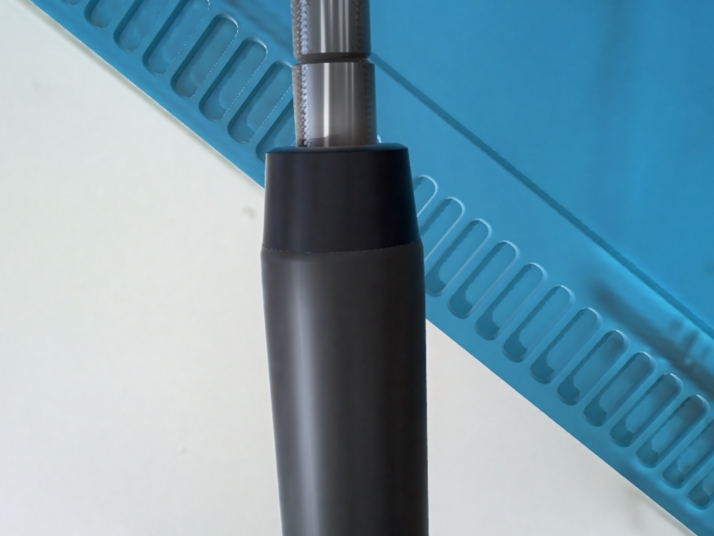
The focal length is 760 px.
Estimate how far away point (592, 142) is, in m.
0.139
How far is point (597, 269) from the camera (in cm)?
14.1
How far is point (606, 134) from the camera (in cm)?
13.8
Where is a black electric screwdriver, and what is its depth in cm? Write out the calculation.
Location: (328, 416)
Opposite edges: (263, 315), (425, 311)
Span in pixels = √((425 − 263)² + (315 − 311)²) = 162 px
True span ≈ 1.7 cm
Distance = focal length × true span ÷ span in pixels = 760 × 1.7 ÷ 162 = 8.0 cm
